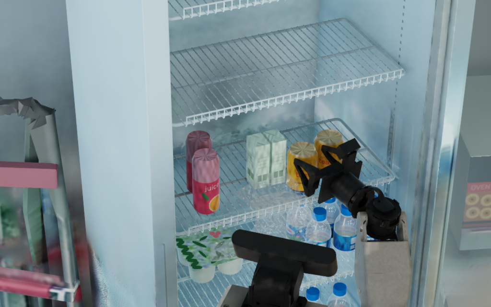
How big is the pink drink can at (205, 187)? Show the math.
Real span ≈ 13.5 cm
Edge pixels: (205, 148), (206, 214)
Span in pixels = sqrt((206 - 205)^2 + (214 - 148)^2) = 66 px
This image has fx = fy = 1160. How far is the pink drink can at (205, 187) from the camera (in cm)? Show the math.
Depth = focal length * real span / span in pixels = 1160 * 13.5 / 66 = 237.3 cm
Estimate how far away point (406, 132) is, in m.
2.387
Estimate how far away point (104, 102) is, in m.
2.316
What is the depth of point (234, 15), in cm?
255.8
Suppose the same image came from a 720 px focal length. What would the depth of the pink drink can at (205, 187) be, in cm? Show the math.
Depth = focal length * real span / span in pixels = 720 * 13.5 / 66 = 147.3 cm
